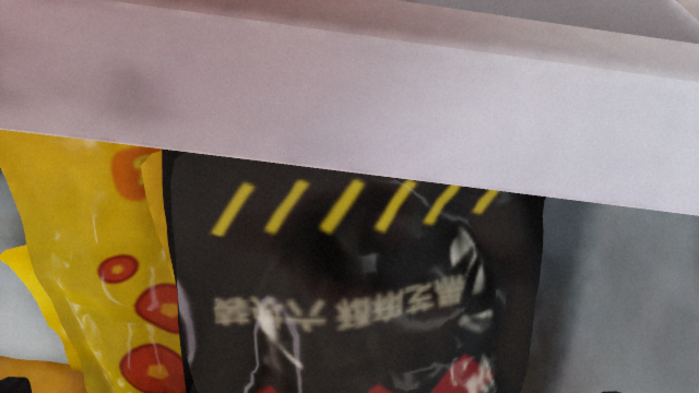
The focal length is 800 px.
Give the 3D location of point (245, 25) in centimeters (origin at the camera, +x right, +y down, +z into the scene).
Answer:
(-1.0, -1.6, 7.4)

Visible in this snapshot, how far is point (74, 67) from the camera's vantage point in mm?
77

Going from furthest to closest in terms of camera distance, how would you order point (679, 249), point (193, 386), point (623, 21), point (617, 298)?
point (193, 386) → point (617, 298) → point (679, 249) → point (623, 21)

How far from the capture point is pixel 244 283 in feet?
0.578

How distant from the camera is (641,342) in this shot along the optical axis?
0.560ft

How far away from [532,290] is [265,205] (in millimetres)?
69

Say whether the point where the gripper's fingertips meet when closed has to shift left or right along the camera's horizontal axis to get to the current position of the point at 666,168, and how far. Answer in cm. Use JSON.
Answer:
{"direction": "right", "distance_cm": 3.9}

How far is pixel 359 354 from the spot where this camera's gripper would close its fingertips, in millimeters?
71

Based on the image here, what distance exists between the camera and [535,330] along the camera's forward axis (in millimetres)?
226

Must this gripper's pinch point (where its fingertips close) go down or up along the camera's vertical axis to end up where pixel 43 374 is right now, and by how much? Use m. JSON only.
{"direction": "down", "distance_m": 0.036}

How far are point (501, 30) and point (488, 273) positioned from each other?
11.6 cm

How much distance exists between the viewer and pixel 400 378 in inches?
7.52

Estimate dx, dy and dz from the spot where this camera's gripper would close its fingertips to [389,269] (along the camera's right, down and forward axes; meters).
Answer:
(0.014, -0.015, 0.064)

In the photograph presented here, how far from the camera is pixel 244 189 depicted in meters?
0.166

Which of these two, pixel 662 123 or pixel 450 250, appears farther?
pixel 450 250

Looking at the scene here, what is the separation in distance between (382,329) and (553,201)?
0.064 metres

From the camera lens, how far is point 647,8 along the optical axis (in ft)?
0.454

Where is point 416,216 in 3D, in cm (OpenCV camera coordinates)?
(1.5, 0.4, 17.7)

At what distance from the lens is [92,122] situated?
82mm

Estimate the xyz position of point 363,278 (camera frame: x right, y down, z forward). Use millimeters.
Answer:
(3, 18, 176)

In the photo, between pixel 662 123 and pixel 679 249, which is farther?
pixel 679 249

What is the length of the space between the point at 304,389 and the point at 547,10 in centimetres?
10.4

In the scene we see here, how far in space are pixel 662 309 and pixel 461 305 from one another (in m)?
0.045

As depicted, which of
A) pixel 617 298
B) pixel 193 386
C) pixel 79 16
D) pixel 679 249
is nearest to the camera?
pixel 79 16

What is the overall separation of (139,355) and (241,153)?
186 mm

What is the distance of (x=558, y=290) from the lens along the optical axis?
211 millimetres
